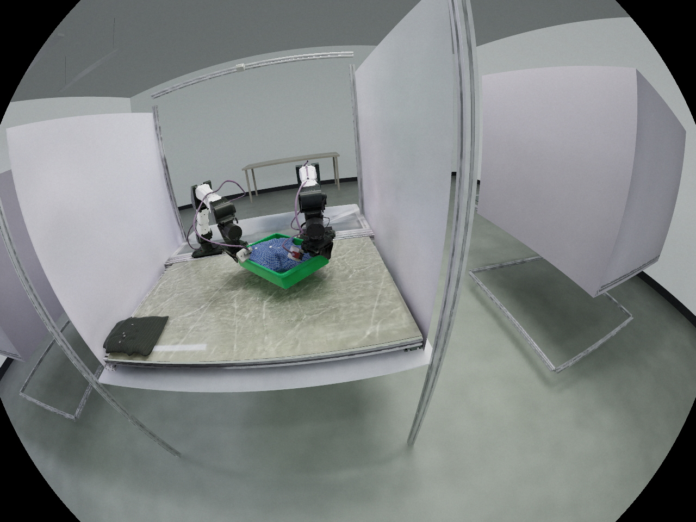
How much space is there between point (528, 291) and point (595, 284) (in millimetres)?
1267

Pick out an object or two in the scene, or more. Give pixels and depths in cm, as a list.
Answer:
- green bin [295, 275]: 86.8 cm

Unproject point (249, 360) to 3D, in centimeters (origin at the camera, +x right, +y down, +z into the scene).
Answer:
(-27.9, 28.1, 65.6)

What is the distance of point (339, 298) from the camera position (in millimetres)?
877

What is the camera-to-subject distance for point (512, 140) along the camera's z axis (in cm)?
117.2

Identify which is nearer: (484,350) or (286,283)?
(286,283)

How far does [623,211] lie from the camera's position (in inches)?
22.83

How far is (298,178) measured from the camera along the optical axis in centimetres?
95.6

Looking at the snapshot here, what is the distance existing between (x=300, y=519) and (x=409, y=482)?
518 millimetres

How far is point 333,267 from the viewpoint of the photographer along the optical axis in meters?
1.064

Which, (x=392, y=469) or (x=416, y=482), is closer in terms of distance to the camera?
(x=416, y=482)

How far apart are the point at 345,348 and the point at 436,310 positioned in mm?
1384

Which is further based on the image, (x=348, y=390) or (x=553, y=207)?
(x=348, y=390)

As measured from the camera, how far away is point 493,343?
1.505m

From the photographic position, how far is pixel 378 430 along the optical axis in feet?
3.624

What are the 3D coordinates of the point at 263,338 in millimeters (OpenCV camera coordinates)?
(-254, 234, 727)

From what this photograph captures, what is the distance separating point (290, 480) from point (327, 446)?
260 mm

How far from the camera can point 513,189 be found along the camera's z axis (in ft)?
4.184
